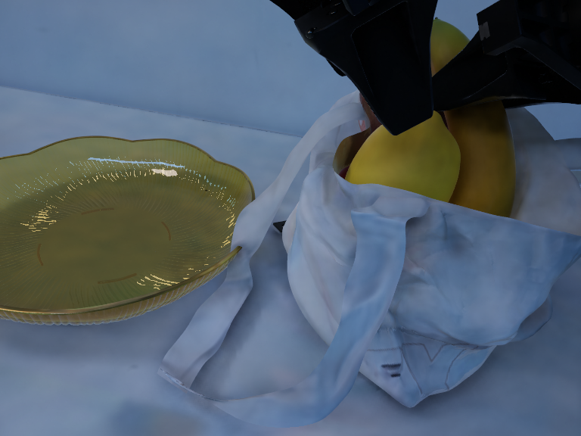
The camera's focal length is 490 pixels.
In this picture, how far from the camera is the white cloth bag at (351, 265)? Approx. 10.0in.
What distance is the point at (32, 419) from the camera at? Approx. 10.6in.
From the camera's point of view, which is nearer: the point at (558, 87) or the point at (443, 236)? The point at (443, 236).
